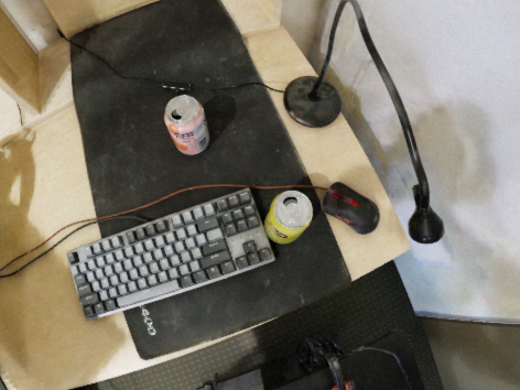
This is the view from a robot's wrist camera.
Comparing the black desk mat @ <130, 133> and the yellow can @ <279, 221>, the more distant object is the black desk mat.
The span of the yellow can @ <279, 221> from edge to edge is 5.9 cm.
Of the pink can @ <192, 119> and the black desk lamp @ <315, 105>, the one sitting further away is the black desk lamp.
